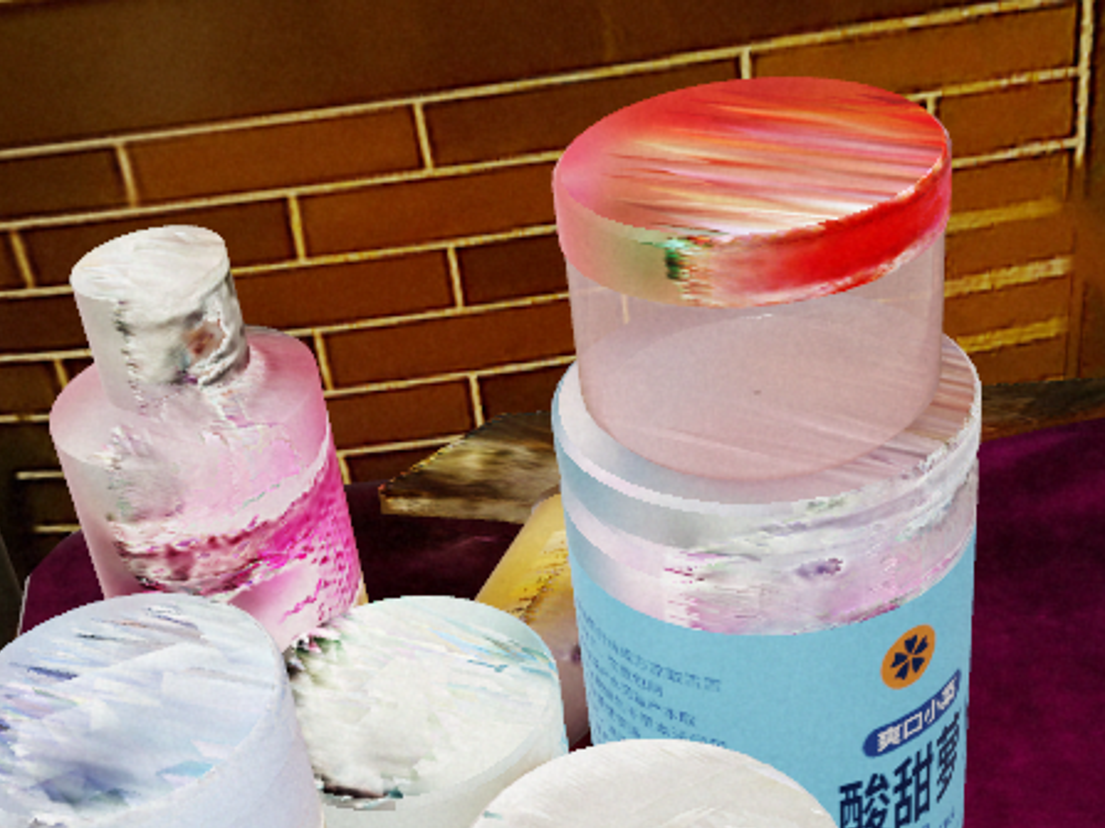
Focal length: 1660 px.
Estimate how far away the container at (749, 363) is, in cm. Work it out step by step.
True span ≈ 8.2 cm
Endpoints: (578, 376), (941, 350)
Span in pixels = √((941 − 578)² + (376 − 350)²) = 364 px
Distance from the camera = focal length × true span ÷ span in pixels = 1660 × 8.2 ÷ 364 = 37.4 cm
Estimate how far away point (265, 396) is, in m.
0.49
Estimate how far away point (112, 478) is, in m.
0.48
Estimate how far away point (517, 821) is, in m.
0.39
